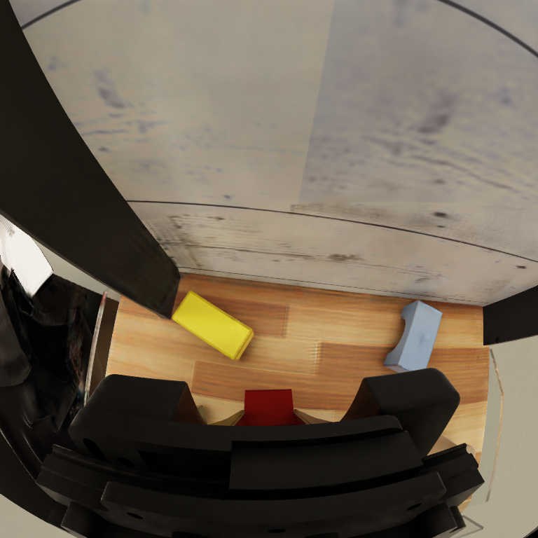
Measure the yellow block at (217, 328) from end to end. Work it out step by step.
Real size ≈ 6.2 cm
Endpoints: (180, 304), (246, 347)
Size in pixels = √((246 - 180)² + (347 - 304)²) = 79 px
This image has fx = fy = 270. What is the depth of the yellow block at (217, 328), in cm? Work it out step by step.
Distance from the camera = focal length · real size / size in pixels = 270 · 6.2 / 79 = 21.2 cm
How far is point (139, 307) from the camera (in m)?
0.234
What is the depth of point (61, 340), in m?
0.282
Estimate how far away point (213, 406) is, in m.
0.207
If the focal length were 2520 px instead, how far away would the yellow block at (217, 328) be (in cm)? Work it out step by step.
Distance from the camera = focal length · real size / size in pixels = 2520 · 6.2 / 79 = 197.8 cm
